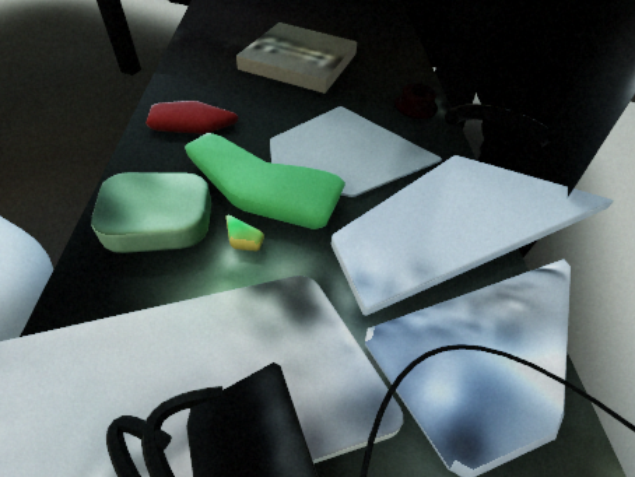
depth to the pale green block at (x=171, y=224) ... 18.9 cm
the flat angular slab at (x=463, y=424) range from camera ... 13.7 cm
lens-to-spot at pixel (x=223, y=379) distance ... 15.2 cm
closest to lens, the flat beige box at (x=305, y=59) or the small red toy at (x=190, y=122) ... The small red toy
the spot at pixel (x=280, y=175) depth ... 20.7 cm
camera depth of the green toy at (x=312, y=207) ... 19.9 cm
